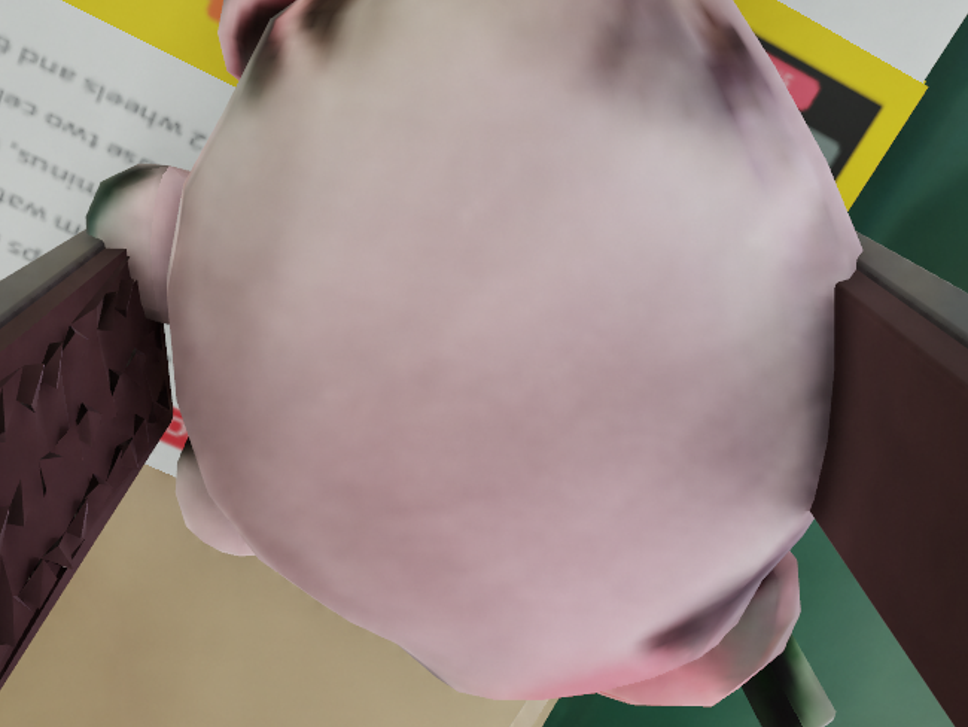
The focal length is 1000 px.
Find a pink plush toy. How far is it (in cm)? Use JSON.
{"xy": [524, 259], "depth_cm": 6.9}
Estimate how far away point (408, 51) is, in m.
0.071
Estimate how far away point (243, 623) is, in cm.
16.3
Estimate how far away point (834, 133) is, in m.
0.135
